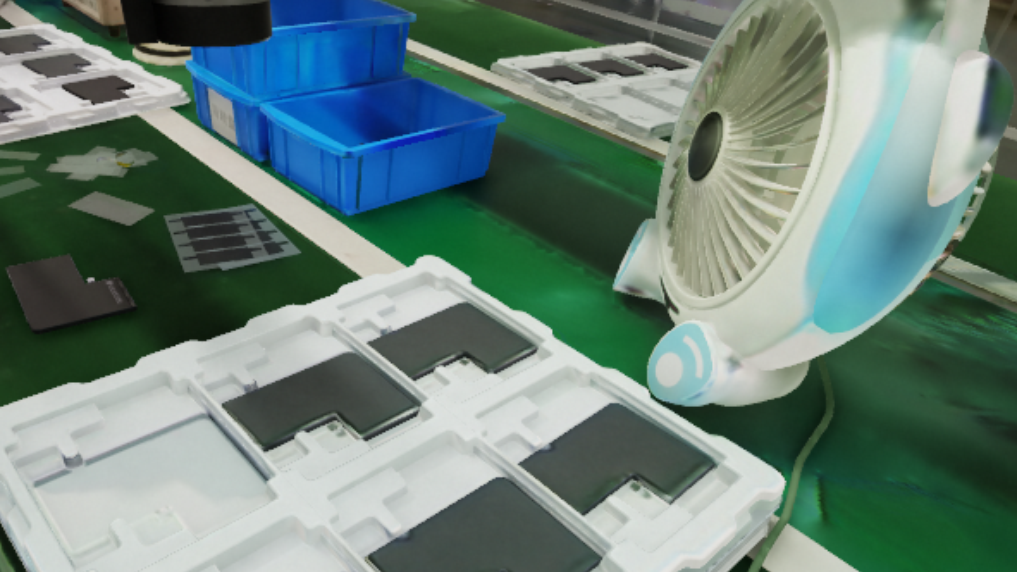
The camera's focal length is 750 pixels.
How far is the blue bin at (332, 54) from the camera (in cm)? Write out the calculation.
Actual size ≈ 23.0 cm
Edges: (191, 56), (416, 20)
Size in pixels = √((416 - 191)² + (56 - 20)²) = 228 px
Depth = focal length · actual size / size in pixels = 750 · 23.0 / 228 = 75.7 cm
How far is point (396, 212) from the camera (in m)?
0.684
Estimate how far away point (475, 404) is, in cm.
42.1
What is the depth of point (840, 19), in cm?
37.2
